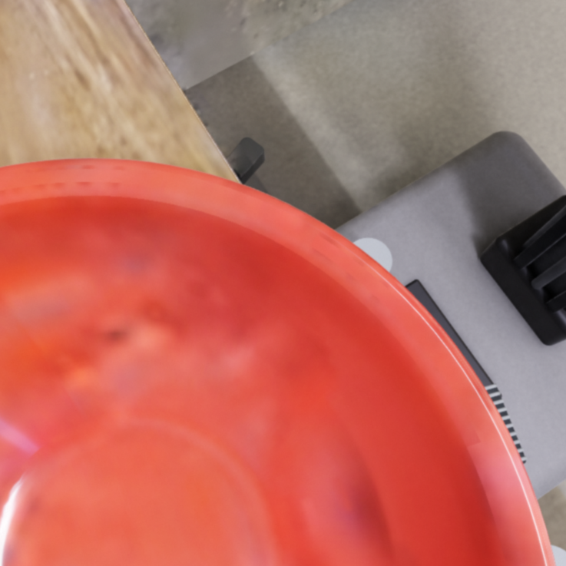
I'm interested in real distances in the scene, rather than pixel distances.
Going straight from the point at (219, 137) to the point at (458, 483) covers 43.6 in.
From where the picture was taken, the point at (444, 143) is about 44.6 in away.
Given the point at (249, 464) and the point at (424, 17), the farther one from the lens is the point at (424, 17).
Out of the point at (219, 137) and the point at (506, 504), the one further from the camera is the point at (219, 137).
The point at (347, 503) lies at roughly 5.0 in from the camera.
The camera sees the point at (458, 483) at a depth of 4.0 in.
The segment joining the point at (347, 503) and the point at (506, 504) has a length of 1.6 in.
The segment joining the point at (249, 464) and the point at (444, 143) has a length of 42.6 in.
